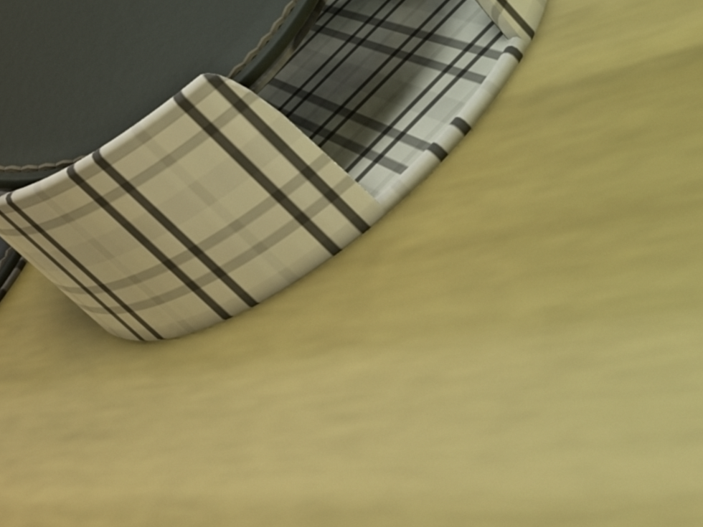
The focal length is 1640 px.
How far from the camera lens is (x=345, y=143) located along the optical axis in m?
0.300

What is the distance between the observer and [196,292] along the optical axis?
0.282 m

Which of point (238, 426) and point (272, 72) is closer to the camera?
point (238, 426)

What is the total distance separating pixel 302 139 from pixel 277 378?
1.57 inches

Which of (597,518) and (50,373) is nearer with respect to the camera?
(597,518)

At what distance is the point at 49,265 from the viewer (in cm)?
29.7

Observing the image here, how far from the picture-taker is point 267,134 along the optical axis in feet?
0.874

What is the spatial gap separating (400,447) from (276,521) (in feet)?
0.070

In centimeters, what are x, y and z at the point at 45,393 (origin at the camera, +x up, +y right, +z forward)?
(-2.5, -5.9, 31.4)

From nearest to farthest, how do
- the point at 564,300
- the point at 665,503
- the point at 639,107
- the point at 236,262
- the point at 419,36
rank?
the point at 665,503 < the point at 564,300 < the point at 639,107 < the point at 236,262 < the point at 419,36

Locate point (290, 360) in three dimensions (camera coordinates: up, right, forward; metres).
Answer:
(-0.015, -0.010, 0.259)

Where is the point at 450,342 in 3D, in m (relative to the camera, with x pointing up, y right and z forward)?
(-0.011, 0.014, 0.231)

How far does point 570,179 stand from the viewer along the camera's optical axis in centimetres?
24.2

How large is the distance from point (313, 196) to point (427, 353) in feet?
0.157

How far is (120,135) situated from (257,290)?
35 millimetres

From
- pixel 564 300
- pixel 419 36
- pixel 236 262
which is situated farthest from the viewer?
pixel 419 36

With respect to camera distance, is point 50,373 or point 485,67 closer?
point 485,67

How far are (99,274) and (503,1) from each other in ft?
0.280

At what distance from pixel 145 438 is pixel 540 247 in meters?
0.078

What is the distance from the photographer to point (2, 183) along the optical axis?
285 mm

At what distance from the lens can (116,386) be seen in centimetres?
29.5

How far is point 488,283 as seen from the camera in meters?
0.236

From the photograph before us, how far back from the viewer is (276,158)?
268mm
